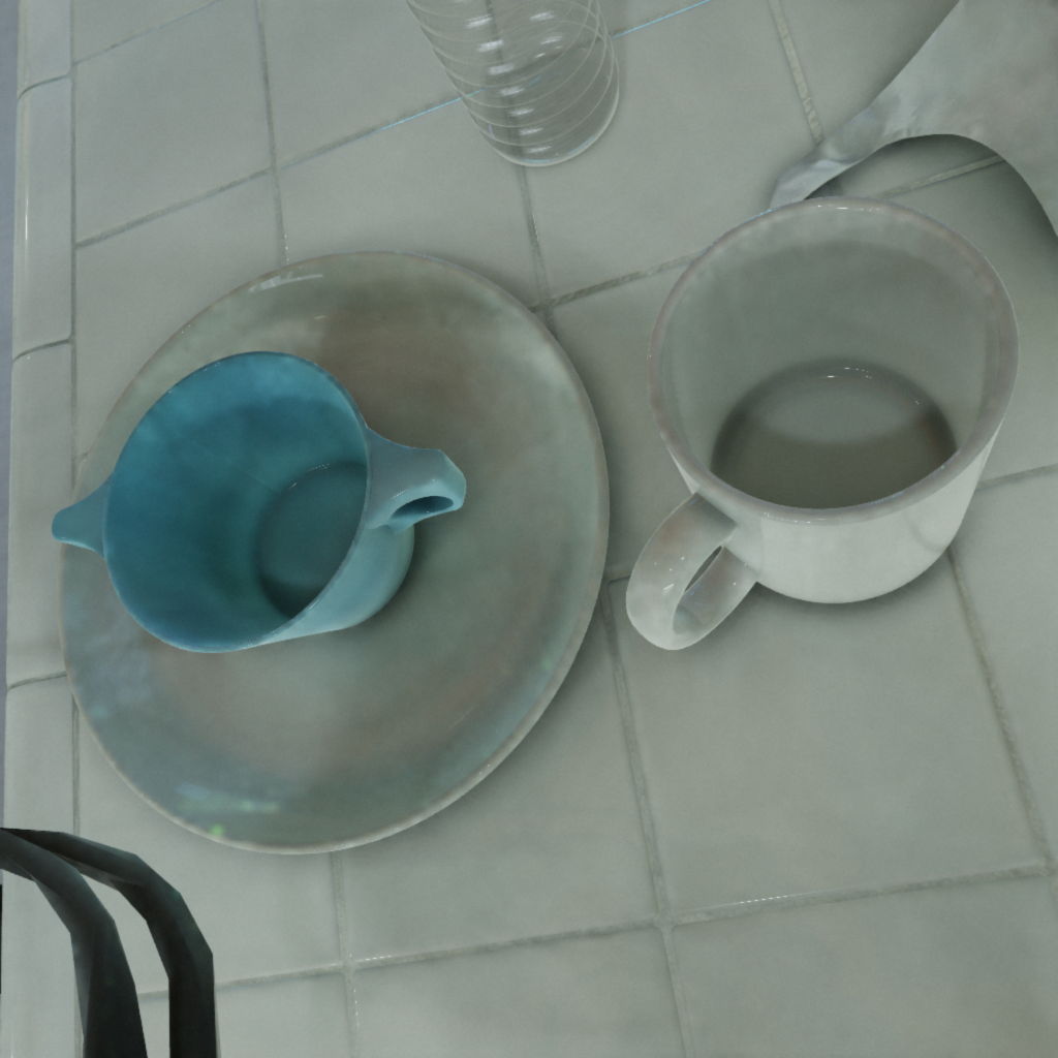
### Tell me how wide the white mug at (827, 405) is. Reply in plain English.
It's about 3.0 in across.

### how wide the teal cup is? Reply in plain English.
roughly 4.0 in

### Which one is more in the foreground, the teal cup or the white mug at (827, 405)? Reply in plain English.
Should be the white mug.

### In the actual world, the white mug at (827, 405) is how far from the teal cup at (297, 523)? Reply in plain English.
7.7 in

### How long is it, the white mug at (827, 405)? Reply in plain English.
I'd guess 4.5 in.

